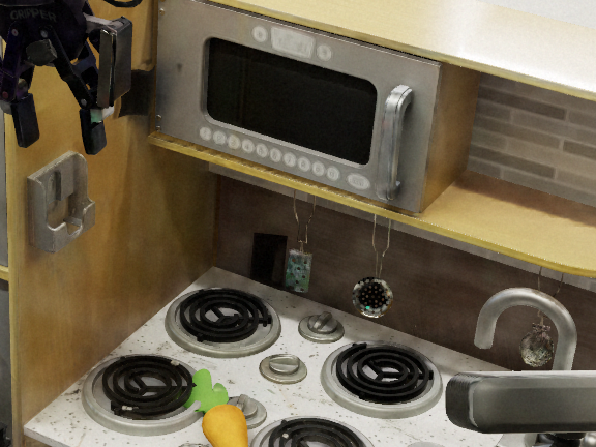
The distance from the camera to the rectangular hanging slab located at (303,281) comes out to 5 feet.
Of the two, the point at (79,30) and the hob knob located at (277,366), the one nearest the camera is the point at (79,30).
In camera coordinates, the point at (318,152) has a depth of 5 feet.
Measured in 3D, the distance from the point at (449,216) to the hob knob located at (277,366) is 1 foot.
The point at (542,249) appears at a camera distance of 4 feet.
The faucet located at (490,316) is at a depth of 5 feet.
